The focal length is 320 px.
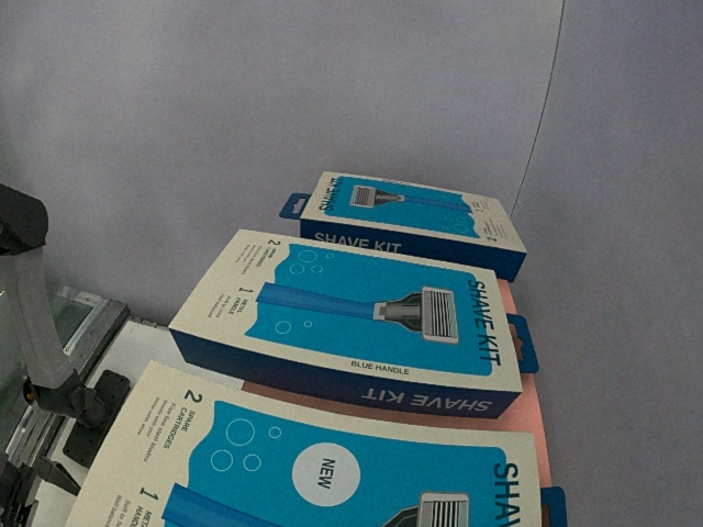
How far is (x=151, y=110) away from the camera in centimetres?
35.6

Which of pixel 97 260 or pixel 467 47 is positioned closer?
pixel 467 47

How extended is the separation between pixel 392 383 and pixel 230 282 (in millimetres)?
110

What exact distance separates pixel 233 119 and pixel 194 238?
0.741ft

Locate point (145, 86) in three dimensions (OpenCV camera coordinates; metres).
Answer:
(-0.288, -0.248, 0.333)

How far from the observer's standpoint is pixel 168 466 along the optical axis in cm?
9.4

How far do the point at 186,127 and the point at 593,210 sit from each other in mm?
491

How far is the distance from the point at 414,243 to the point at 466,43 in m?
0.248

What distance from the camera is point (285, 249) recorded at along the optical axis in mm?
211

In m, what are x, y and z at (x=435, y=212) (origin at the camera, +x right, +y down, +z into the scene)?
(0.074, -0.045, 0.272)

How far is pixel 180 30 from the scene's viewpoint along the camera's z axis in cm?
28.6

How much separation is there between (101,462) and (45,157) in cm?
66.3

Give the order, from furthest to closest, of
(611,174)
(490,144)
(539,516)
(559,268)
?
(490,144), (559,268), (611,174), (539,516)

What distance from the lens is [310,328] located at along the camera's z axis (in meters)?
0.161

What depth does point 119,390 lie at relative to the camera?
1.469 ft

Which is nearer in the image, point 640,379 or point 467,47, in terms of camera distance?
point 640,379

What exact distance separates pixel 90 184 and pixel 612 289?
75.1 cm

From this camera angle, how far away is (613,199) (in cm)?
19.8

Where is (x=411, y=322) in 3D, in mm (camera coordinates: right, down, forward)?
(33, 32, 170)

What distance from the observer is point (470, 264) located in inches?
9.96

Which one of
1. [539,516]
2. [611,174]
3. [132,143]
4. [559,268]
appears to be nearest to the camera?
[539,516]

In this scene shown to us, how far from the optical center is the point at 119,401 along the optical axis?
0.435 metres
